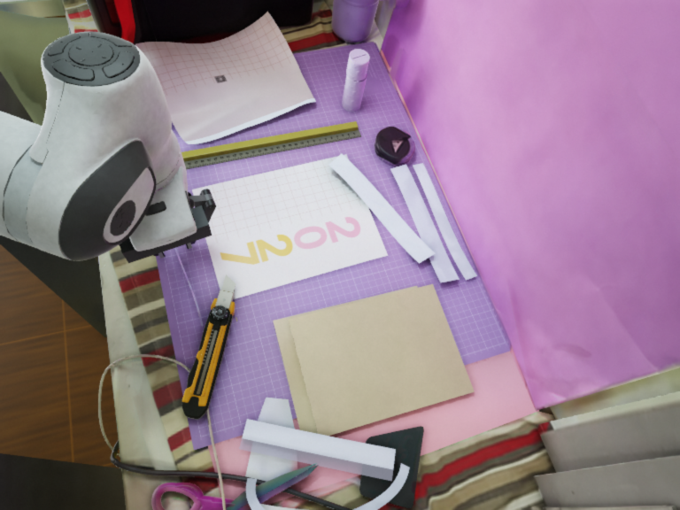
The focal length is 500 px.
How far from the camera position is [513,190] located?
63.9 centimetres

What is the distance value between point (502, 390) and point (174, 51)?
2.407 ft

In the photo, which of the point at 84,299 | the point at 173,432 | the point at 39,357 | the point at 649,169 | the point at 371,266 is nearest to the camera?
the point at 649,169

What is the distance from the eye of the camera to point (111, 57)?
387 mm

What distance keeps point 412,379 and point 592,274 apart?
0.264 meters

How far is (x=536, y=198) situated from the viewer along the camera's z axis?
0.601 meters

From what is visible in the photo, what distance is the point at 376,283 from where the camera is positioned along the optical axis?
2.401 ft

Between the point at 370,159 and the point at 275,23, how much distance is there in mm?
296

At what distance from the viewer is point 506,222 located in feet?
2.187

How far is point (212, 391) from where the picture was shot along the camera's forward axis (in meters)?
0.631

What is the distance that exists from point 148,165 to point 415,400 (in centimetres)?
44.4

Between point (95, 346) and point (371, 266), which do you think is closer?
point (371, 266)

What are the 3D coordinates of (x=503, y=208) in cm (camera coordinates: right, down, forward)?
(21.6, -6.1, 66.6)

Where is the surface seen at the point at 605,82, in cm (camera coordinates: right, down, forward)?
(24.9, -16.1, 47.3)

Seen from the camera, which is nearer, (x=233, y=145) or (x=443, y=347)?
(x=443, y=347)

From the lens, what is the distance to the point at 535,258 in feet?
2.048

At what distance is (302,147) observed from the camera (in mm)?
813
